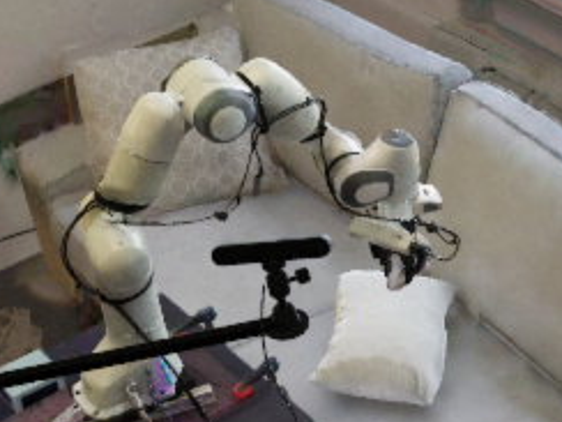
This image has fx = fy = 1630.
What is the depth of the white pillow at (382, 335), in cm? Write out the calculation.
Physical size ~ 24.4 cm
Edge pixels: (336, 327), (444, 346)
Size in pixels = sqrt((444 - 336)**2 + (346 - 327)**2) = 110 px
Depth = focal length * physical size / size in pixels = 1630 * 24.4 / 110 = 361.6 cm
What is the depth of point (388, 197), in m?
3.19
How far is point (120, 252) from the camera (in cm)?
295.8
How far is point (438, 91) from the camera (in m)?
3.94
